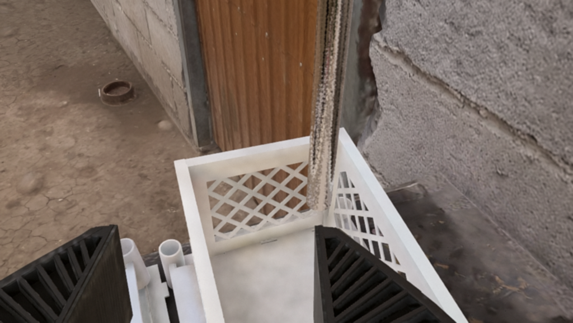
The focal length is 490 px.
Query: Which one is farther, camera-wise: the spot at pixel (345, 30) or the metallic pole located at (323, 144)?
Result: The metallic pole located at (323, 144), I'd say.
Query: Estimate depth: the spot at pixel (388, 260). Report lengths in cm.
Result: Estimated at 49.9 cm.
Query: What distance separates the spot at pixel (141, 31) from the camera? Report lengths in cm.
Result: I'd say 194.5 cm.
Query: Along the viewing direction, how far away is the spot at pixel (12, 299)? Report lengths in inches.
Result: Close to 3.4 in.
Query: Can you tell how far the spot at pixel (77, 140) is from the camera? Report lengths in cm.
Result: 183.8 cm or so.
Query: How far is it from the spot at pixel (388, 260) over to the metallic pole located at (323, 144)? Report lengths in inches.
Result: The distance is about 10.8 in.
